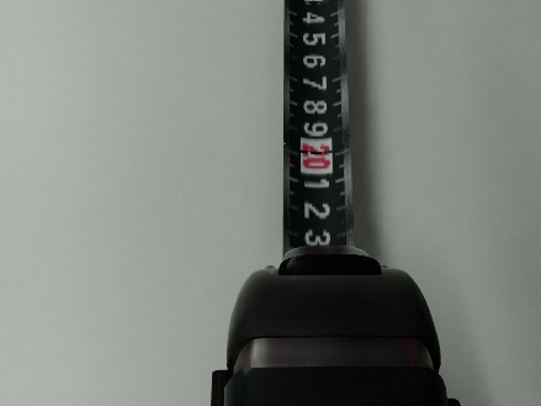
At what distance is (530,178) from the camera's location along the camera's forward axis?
0.292 meters

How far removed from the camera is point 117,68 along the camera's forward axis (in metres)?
0.321

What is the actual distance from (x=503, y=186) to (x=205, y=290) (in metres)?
0.113

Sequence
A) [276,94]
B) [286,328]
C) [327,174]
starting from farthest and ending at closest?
[276,94] → [327,174] → [286,328]

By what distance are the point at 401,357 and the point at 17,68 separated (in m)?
0.226

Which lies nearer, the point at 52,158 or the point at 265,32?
the point at 52,158

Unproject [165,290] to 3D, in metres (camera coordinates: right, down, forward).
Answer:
(-0.035, 0.029, 0.273)

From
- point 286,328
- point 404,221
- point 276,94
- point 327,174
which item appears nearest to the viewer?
point 286,328

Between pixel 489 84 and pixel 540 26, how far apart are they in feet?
0.124

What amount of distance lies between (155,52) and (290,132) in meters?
0.086

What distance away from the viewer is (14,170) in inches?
11.74

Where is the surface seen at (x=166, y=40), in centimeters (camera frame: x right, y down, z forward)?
(-4.1, -6.5, 32.8)

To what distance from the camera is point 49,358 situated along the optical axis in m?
0.262

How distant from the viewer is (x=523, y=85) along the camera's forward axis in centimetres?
31.3

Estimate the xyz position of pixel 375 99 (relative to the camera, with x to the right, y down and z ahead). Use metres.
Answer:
(0.040, -0.040, 0.311)

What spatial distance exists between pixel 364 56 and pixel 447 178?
2.49 inches

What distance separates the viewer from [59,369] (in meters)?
0.260

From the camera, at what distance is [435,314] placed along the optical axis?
26.7 centimetres

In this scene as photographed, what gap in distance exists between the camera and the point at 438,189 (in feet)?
0.953

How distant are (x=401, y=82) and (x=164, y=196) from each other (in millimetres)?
102

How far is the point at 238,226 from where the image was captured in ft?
0.934

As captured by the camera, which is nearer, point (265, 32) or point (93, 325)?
point (93, 325)

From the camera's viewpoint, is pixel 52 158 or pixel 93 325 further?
pixel 52 158
